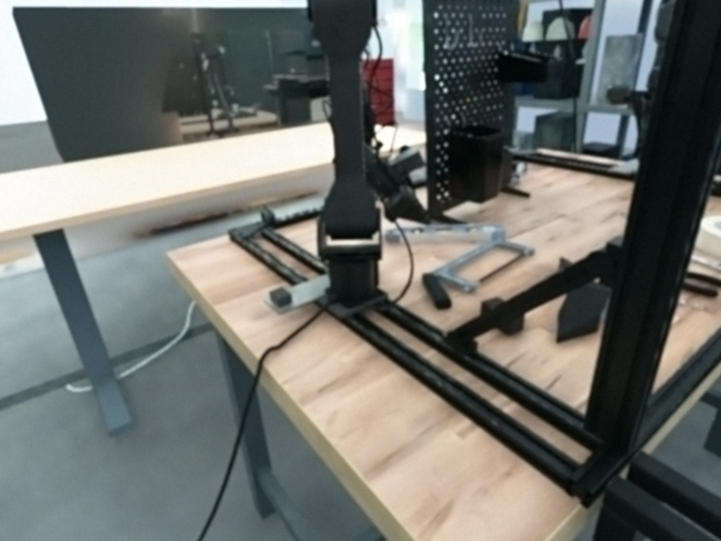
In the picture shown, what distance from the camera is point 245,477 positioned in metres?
1.287

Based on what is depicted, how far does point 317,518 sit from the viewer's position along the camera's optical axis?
116.7cm

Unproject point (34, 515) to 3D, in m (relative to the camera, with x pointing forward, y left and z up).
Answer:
(1.214, 0.873, -0.654)

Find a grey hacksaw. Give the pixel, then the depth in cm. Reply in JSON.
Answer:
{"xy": [435, 290], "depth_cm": 65.1}

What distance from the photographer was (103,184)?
142.7cm

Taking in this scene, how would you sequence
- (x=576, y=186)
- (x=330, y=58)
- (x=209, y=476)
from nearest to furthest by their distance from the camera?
(x=330, y=58)
(x=576, y=186)
(x=209, y=476)

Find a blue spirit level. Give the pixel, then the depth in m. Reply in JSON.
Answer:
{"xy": [429, 231], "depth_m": 0.857}

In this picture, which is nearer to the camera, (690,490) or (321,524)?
(690,490)

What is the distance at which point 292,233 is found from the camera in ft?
3.047

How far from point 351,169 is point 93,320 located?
1419mm

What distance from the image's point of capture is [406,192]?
2.406 feet

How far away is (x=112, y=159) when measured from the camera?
1776 mm

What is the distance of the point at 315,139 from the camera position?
1.948 metres

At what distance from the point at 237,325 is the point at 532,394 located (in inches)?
15.44

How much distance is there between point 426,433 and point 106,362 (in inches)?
63.00

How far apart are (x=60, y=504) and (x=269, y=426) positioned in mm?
585

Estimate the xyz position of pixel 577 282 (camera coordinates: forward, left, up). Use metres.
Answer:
(0.367, -0.178, -0.009)

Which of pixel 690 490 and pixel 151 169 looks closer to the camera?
pixel 690 490

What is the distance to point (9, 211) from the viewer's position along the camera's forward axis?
3.964ft
